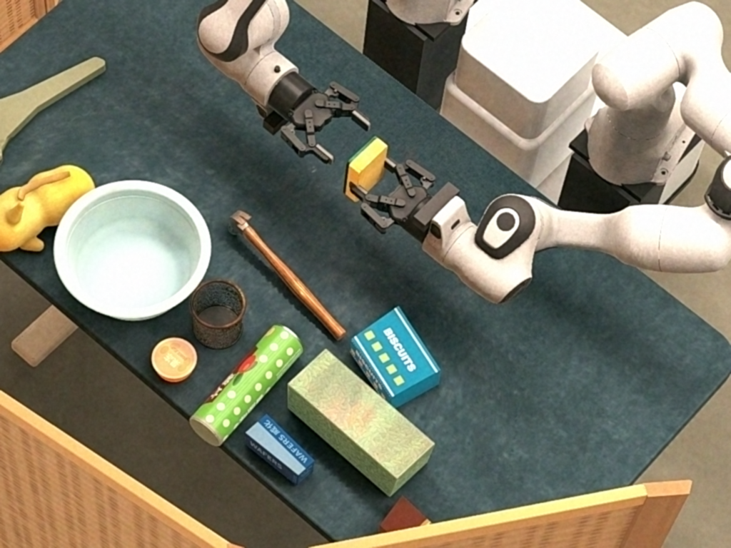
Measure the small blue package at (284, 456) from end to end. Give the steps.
Actual size ≈ 12.5 cm
Endpoints: (252, 426), (306, 477)
Size in the image = √((306 - 252)² + (477 - 426)²) = 74 px
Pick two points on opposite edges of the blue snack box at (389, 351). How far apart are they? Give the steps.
Actual size ≈ 14.6 cm
Endpoints: (371, 324), (418, 395)
Size in the image = √((418 - 371)² + (395 - 324)²) = 85 px
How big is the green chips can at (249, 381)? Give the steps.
Actual size ≈ 22.0 cm
Endpoints: (211, 424), (293, 333)
Size in the image = √((293 - 211)² + (424 - 333)²) = 122 px
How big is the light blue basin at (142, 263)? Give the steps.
Actual size ≈ 26.6 cm
Endpoints: (64, 215), (199, 282)
Size in the image = √((199 - 64)² + (282 - 215)²) = 151 px
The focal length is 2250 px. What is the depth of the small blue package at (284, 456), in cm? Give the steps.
Distance = focal length × actual size / size in the image = 2250 × 12.5 / 74 = 380.1 cm
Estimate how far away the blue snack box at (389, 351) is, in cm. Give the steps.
Distance = focal length × actual size / size in the image = 2250 × 14.6 / 85 = 386.5 cm
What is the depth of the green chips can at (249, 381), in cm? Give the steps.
Distance = focal length × actual size / size in the image = 2250 × 22.0 / 122 = 405.7 cm
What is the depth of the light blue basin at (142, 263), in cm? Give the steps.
Distance = focal length × actual size / size in the image = 2250 × 26.6 / 151 = 396.4 cm
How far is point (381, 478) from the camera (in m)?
3.771
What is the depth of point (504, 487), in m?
3.829
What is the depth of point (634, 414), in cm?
390.5
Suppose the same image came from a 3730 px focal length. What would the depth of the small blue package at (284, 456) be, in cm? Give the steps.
Distance = focal length × actual size / size in the image = 3730 × 12.5 / 74 = 630.1 cm
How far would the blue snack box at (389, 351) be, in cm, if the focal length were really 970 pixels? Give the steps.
Distance = focal length × actual size / size in the image = 970 × 14.6 / 85 = 166.6 cm
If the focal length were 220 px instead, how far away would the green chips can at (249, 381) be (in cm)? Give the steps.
Distance = focal length × actual size / size in the image = 220 × 22.0 / 122 = 39.7 cm
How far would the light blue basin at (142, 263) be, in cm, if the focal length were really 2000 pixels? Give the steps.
Distance = focal length × actual size / size in the image = 2000 × 26.6 / 151 = 352.3 cm
